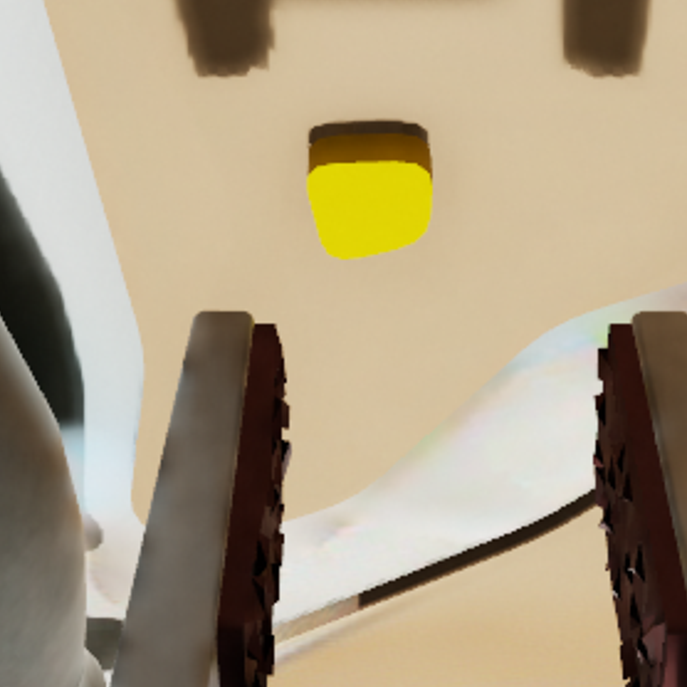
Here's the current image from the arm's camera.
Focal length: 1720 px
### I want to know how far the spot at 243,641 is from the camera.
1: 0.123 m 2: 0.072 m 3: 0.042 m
1

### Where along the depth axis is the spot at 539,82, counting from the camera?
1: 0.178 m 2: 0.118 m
1

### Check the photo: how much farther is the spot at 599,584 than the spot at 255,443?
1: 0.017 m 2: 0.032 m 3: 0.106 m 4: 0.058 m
3

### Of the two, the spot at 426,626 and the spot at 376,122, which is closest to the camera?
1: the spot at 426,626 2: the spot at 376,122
2

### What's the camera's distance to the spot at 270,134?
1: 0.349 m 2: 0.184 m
2

